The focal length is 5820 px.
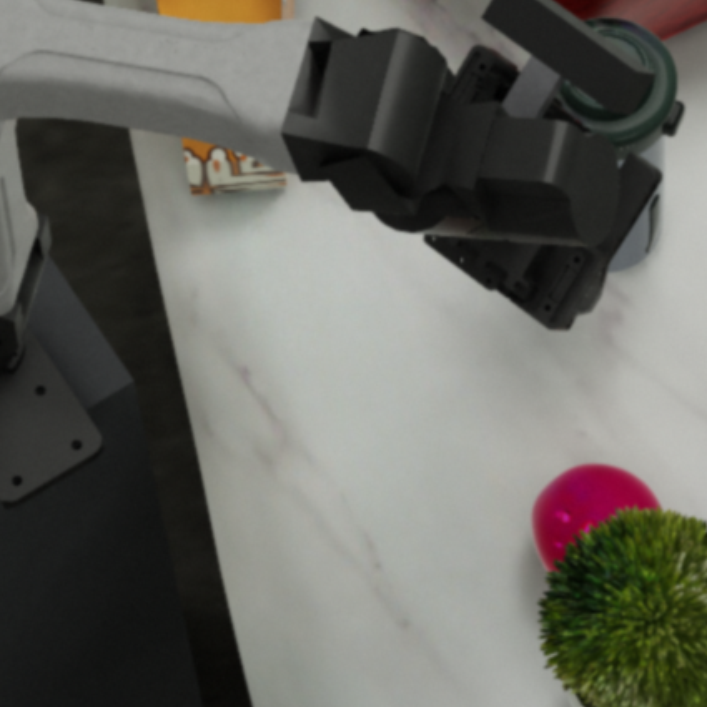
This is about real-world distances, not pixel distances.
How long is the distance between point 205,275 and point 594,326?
9.04 inches

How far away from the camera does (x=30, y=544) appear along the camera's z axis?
3.486 meters

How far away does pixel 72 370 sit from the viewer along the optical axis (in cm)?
337.0

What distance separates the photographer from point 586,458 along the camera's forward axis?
10.937ft

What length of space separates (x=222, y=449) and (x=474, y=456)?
147 millimetres

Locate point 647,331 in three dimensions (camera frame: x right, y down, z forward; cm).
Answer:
(17.0, -1.2, 336.1)

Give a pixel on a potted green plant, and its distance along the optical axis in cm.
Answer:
(679, 661), 306.2 cm

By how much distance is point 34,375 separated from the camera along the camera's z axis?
132.15 inches

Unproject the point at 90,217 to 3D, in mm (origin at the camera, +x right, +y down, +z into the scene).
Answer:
(-189, -98, 4191)

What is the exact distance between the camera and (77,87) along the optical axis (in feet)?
9.569

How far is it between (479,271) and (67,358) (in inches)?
15.89

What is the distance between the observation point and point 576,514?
324.6 centimetres

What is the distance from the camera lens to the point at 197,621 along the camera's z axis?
13.358 feet

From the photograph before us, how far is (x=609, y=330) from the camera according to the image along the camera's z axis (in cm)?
336.3
